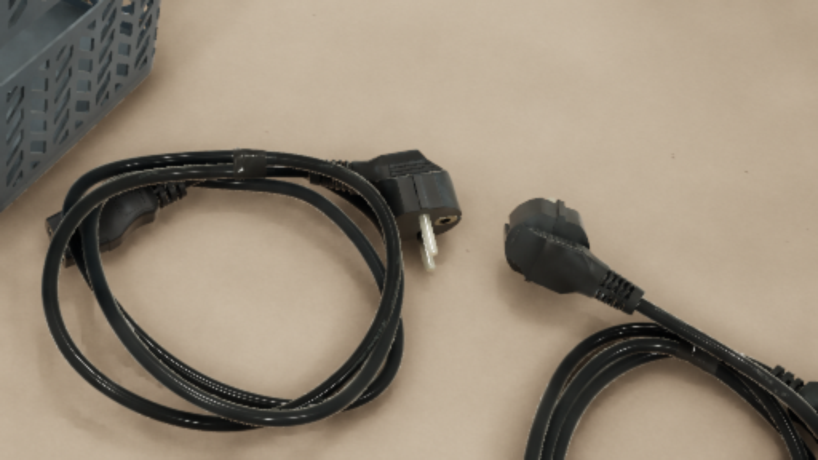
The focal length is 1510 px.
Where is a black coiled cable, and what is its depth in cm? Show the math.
Location: (115, 210)
Endpoints: (41, 288), (404, 291)
Size in the image = √((404 - 41)² + (291 - 288)²) = 363 px
Physical size ≈ 15.0 cm
Distance from the camera = focal length × physical size / size in the image = 1510 × 15.0 / 363 = 62.4 cm
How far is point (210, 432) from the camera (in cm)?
60.0
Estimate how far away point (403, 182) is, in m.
0.668
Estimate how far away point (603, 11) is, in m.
0.843
